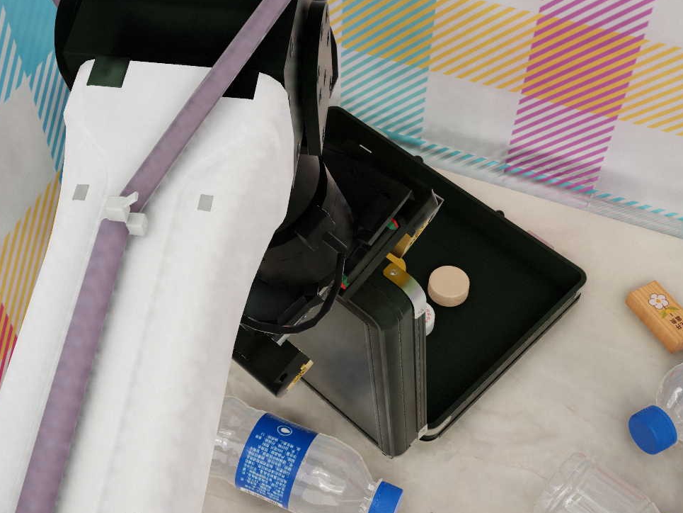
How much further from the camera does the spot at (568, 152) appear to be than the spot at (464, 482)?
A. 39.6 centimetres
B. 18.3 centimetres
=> B
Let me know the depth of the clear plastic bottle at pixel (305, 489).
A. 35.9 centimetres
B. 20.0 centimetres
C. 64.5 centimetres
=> C
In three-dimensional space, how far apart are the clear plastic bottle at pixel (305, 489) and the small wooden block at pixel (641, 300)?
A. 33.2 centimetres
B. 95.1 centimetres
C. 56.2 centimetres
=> A
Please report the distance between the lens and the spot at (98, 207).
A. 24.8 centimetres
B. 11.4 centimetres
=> A
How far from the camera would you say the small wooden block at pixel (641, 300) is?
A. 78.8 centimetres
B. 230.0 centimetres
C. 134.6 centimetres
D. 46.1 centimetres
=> A
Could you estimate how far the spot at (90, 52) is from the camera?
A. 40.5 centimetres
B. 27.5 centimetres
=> B
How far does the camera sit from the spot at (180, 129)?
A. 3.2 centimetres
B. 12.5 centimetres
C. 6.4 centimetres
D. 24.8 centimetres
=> D
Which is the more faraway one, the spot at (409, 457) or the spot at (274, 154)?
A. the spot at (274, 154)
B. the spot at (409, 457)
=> B
